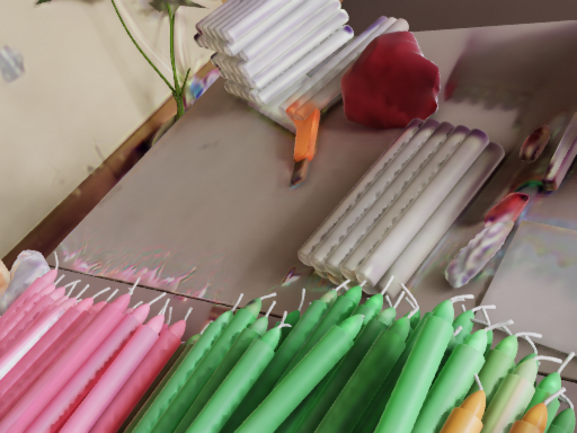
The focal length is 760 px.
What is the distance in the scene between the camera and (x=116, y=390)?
2.532 ft

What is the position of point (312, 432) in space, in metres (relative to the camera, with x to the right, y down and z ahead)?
(0.019, 0.170, 0.604)

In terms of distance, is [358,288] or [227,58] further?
[227,58]

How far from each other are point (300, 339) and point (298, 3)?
666 millimetres

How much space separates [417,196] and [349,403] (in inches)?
11.12

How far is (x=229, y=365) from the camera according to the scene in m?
0.70

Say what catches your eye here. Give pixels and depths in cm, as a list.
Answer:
- packed white candles (399, 197): 80.5 cm
- orange cutter (300, 152): 102.5 cm
- pink candle (120, 415): 76.2 cm
- green candle (310, 376): 61.9 cm

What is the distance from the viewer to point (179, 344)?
32.12 inches

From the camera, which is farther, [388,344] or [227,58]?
[227,58]

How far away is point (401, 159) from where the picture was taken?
857 mm

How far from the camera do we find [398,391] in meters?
0.54

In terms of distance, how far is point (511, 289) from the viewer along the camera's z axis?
2.287 feet

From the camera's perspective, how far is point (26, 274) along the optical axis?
1046 mm

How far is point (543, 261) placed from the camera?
70.4 centimetres

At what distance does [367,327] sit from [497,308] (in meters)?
0.12

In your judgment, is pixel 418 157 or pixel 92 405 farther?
pixel 418 157

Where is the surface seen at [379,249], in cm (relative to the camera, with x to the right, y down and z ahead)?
(9.0, 3.3, 75.9)

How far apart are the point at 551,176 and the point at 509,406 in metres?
0.31
